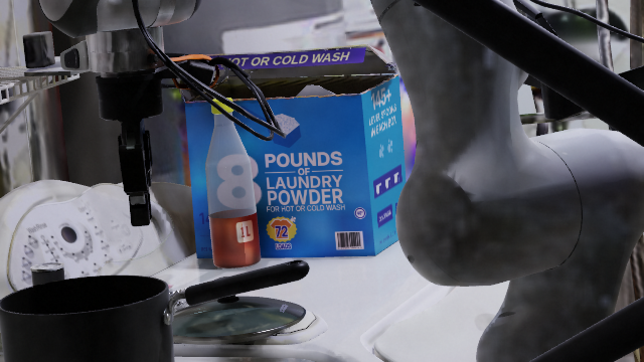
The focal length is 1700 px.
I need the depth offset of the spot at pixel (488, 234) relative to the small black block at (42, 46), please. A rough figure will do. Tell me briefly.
That's about -117 centimetres.
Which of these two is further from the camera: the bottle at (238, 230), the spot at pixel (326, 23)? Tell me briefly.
the spot at pixel (326, 23)
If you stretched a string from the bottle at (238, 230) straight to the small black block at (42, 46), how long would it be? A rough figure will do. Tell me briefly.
Straight line: 39 centimetres.
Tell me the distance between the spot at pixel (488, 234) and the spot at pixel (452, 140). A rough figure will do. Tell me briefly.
Close to 9 centimetres.
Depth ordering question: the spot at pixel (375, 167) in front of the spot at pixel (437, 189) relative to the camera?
No
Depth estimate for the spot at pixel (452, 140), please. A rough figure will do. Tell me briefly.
Its depth is about 135 centimetres.
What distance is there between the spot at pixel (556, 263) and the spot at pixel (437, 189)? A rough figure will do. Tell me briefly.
They're about 14 centimetres apart.
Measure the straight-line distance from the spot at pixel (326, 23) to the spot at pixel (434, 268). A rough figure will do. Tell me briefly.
Best guess: 169 centimetres.
